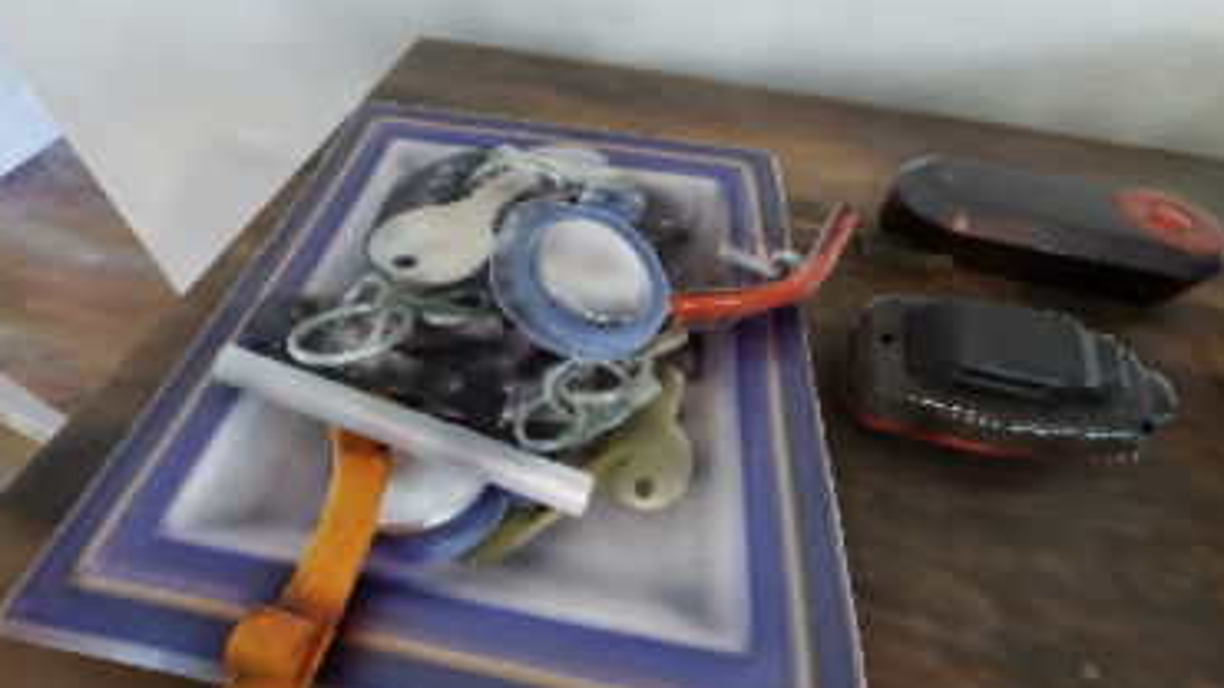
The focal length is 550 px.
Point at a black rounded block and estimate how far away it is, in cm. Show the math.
Pixel: (967, 213)
Opposite edges: (1036, 283), (1055, 175)
Size in the image = sqrt((1055 - 1036)**2 + (283 - 175)**2) = 110 px
Actual size ~ 3.6 cm
Distance from the camera = focal length * actual size / size in the image = 550 * 3.6 / 110 = 18.0 cm
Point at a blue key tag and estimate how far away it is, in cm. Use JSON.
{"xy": [597, 296], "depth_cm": 10.8}
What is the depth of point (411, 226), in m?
0.12
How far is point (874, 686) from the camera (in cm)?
11.0
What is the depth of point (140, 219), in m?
0.48
